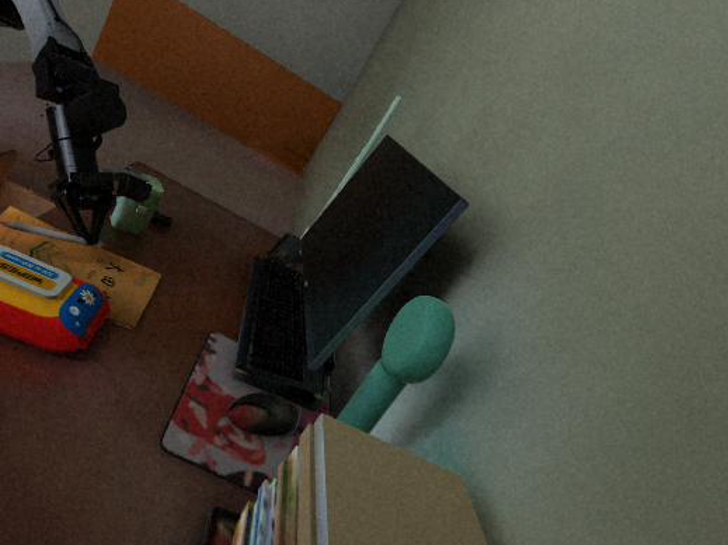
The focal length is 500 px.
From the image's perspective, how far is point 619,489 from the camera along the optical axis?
1.255 feet

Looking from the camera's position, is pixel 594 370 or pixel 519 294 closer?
pixel 594 370

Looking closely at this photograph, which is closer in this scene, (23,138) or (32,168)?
(32,168)

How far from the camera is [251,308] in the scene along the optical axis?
2.957ft

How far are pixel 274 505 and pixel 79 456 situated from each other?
21.1 cm

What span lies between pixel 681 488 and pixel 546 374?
0.168 meters

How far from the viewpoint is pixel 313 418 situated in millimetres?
761

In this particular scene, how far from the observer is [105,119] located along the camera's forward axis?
678mm

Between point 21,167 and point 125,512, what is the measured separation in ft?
4.653

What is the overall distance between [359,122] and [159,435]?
2.003m

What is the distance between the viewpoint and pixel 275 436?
0.671 m

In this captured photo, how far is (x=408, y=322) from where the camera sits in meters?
0.553

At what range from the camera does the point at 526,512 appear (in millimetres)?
445

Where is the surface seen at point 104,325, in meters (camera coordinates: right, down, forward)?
(-0.356, 0.073, 0.670)

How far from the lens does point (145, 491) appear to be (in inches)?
19.57

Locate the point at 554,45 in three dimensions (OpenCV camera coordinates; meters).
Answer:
(0.318, -0.380, 0.859)
